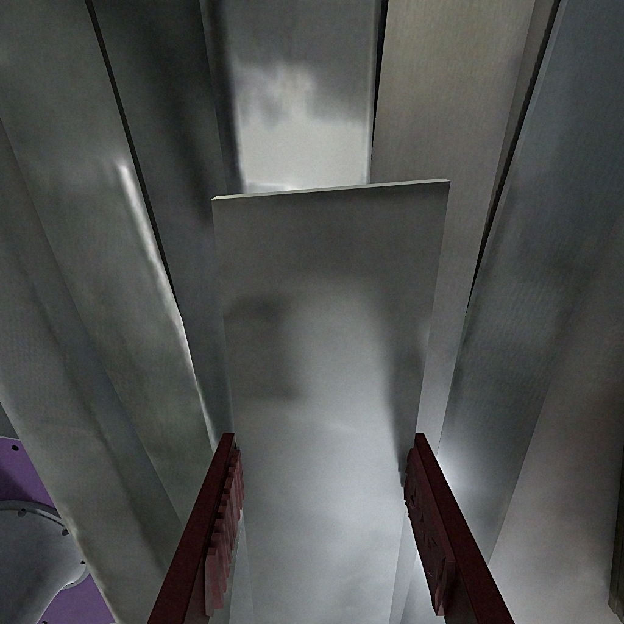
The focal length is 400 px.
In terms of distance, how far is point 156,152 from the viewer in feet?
0.534

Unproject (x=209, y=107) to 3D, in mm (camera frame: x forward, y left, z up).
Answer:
(157, 40, 81)

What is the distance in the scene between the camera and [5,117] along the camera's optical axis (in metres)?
0.162

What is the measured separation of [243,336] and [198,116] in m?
0.100

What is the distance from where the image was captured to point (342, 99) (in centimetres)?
13.0

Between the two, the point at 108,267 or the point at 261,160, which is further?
the point at 108,267

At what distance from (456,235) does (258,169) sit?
0.090 m

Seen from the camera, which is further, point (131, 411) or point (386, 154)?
point (131, 411)

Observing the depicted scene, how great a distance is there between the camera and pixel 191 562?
9.2 cm

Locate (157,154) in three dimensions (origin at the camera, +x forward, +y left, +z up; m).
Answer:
(0.163, 0.063, 0.064)

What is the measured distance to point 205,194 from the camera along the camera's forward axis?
0.556 feet

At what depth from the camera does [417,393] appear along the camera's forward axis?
0.118 m

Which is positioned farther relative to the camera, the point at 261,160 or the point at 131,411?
the point at 131,411

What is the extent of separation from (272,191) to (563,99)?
0.393 feet

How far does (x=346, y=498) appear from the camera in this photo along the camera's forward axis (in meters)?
0.136

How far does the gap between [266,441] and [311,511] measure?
0.113 feet

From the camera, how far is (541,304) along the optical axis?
0.190 m
